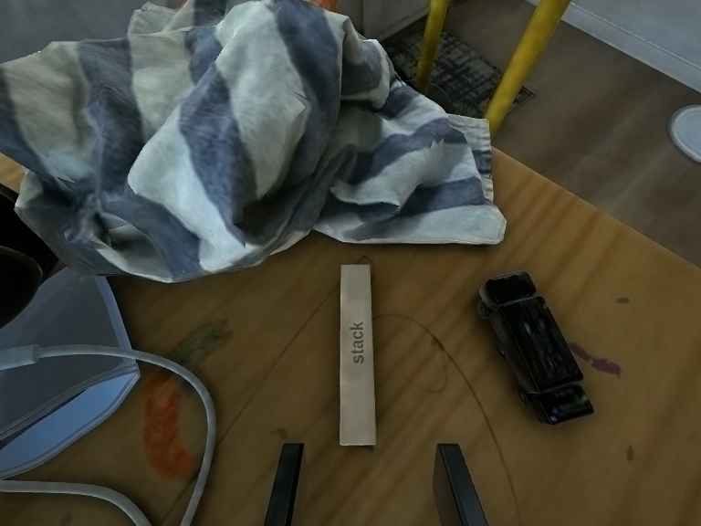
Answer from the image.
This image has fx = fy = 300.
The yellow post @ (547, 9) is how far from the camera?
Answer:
The distance between the lens and the yellow post @ (547, 9) is 716 mm.
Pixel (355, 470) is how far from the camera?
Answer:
The distance between the lens and pixel (355, 470) is 134 mm.
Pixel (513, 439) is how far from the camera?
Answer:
The distance between the lens and pixel (513, 439) is 138 mm.
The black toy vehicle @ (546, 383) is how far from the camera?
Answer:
The distance between the lens and the black toy vehicle @ (546, 383) is 131 mm.
